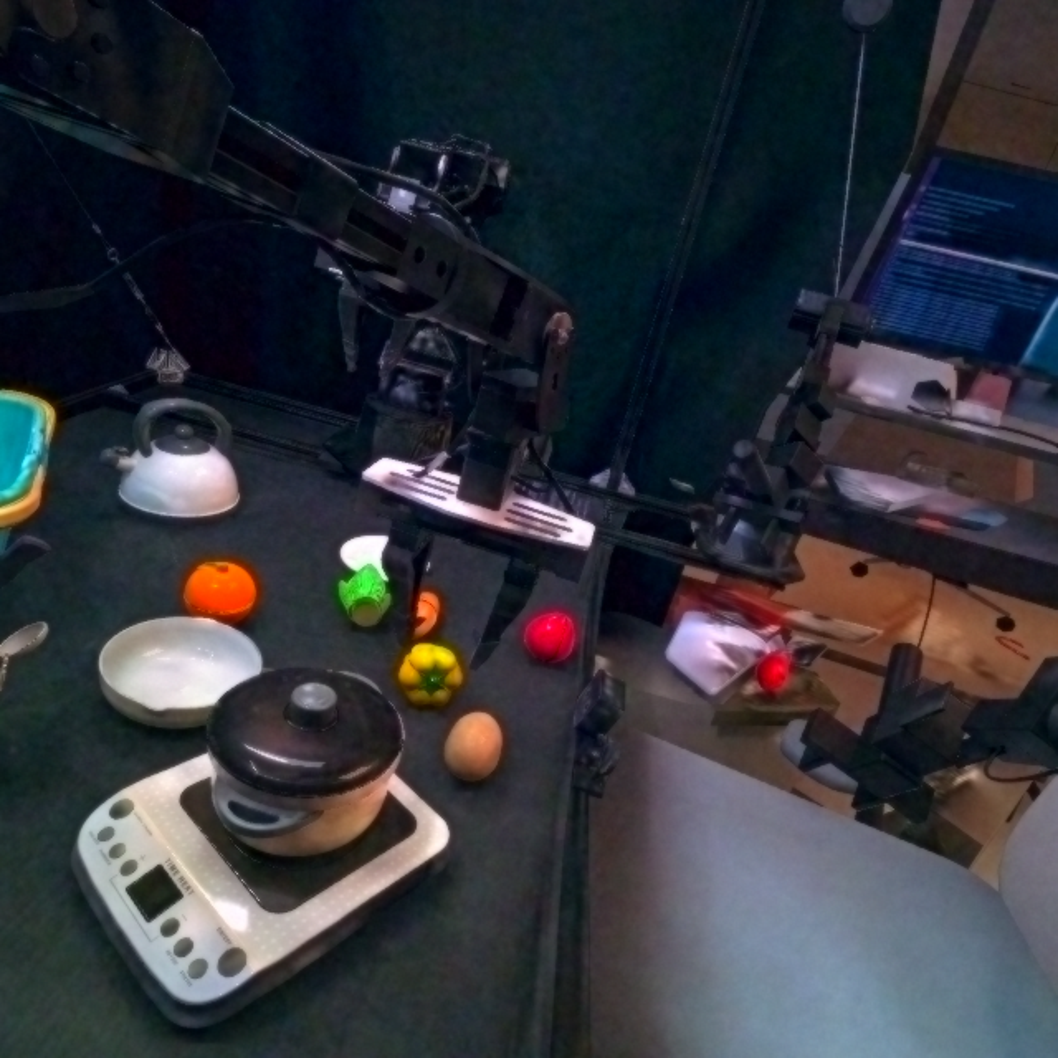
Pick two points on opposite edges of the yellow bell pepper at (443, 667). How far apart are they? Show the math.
Real size ≈ 5.1 cm
Edges: (414, 646), (460, 680)
Apparent size = √((460 − 414)² + (680 − 646)²) = 57 px
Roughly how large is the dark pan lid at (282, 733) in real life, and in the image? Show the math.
Real size ≈ 11.3 cm
Edges: (204, 733), (402, 733)
Apparent size = 402 − 204 = 198 px
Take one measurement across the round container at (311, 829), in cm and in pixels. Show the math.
Real size ≈ 10.0 cm
Edges: (213, 804), (385, 797)
Apparent size = √((385 − 213)² + (804 − 797)²) = 172 px
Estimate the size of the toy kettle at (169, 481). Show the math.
Real size ≈ 13.4 cm
Edges: (160, 400), (174, 525)
Apparent size = √((174 − 160)² + (525 − 400)²) = 126 px
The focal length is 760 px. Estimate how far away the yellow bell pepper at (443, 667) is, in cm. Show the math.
Distance from the camera = focal length × real size / apparent size = 760 × 5.1 / 57 = 68.0 cm
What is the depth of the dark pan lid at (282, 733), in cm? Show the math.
Distance from the camera = focal length × real size / apparent size = 760 × 11.3 / 198 = 43.4 cm
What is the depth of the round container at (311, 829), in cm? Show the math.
Distance from the camera = focal length × real size / apparent size = 760 × 10.0 / 172 = 44.2 cm
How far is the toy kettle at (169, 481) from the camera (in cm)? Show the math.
Distance from the camera = focal length × real size / apparent size = 760 × 13.4 / 126 = 80.8 cm
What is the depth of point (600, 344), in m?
1.16
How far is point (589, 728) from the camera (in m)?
0.65
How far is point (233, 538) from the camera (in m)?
0.83
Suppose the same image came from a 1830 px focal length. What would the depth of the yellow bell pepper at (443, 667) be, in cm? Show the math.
Distance from the camera = focal length × real size / apparent size = 1830 × 5.1 / 57 = 163.7 cm
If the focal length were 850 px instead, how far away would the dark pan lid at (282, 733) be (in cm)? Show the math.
Distance from the camera = focal length × real size / apparent size = 850 × 11.3 / 198 = 48.5 cm
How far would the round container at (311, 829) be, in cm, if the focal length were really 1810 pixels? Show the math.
Distance from the camera = focal length × real size / apparent size = 1810 × 10.0 / 172 = 105.2 cm
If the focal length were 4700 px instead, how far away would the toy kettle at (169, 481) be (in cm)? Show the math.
Distance from the camera = focal length × real size / apparent size = 4700 × 13.4 / 126 = 499.8 cm
